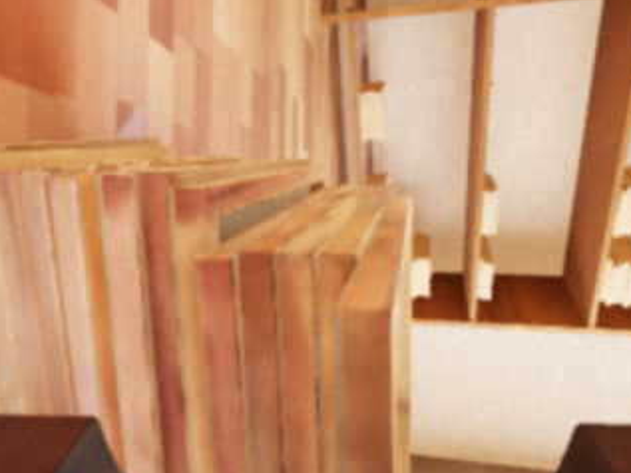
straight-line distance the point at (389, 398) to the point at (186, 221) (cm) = 9.5
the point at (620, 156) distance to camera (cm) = 141.0
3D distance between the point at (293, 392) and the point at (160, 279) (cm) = 6.4
